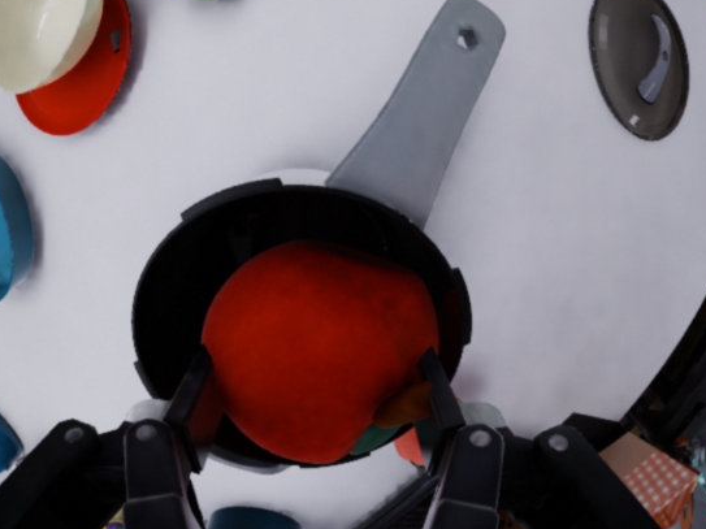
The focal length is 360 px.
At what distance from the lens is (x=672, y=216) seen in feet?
0.666

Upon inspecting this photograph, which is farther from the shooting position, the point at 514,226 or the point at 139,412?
the point at 514,226

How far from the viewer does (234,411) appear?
0.314 ft

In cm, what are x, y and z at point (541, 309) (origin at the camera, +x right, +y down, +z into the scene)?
(12.9, 3.3, 22.1)

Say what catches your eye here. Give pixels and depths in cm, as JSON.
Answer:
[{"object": "large red plush apple", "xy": [343, 377], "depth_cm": 8.8}, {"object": "blue frying pan", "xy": [3, 259], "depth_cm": 17.2}, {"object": "lid", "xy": [657, 65], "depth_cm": 13.7}]

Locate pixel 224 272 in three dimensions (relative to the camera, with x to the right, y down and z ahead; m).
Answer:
(-0.068, 0.005, 0.181)

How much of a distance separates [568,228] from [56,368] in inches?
15.82

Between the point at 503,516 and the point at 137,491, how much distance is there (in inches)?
14.66

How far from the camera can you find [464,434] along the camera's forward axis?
72mm

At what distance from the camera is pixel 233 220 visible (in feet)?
0.562

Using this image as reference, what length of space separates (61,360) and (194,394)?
240 millimetres

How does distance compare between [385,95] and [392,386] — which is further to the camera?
[385,95]

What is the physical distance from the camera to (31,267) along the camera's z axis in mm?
181

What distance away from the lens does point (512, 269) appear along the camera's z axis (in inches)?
8.09

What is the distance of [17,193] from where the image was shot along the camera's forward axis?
15.1 centimetres

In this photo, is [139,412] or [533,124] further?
[533,124]

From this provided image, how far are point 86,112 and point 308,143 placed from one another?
0.130 m

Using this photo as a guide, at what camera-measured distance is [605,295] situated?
0.732 ft
